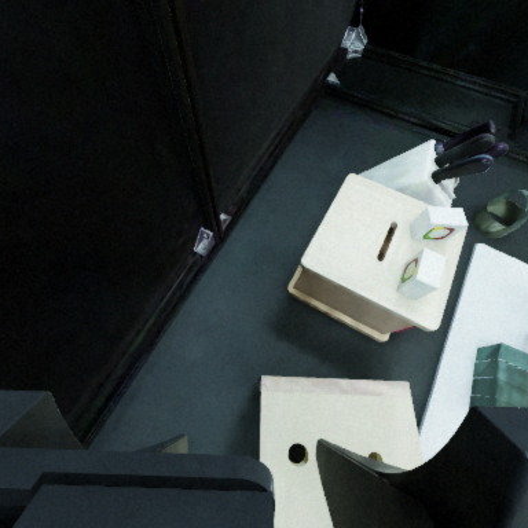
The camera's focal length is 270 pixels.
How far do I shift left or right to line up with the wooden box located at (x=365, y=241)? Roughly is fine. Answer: 12 cm right
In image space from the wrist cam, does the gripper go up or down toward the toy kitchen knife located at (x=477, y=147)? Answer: up
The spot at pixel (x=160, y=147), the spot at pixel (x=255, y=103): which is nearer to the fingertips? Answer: the spot at pixel (x=160, y=147)
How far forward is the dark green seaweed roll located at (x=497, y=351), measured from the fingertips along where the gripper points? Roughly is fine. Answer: 17 cm
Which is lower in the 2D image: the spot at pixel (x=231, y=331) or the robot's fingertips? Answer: the robot's fingertips
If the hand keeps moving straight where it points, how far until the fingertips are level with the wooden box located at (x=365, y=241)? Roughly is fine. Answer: 19 cm
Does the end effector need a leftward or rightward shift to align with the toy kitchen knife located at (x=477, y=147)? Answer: right
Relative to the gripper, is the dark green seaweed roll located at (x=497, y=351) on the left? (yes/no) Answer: no
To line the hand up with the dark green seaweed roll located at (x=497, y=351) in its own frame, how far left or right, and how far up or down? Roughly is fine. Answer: 29 cm right and 6 cm down
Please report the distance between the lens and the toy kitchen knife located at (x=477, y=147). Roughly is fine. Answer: 29 cm
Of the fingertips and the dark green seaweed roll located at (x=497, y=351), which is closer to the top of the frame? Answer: the dark green seaweed roll located at (x=497, y=351)
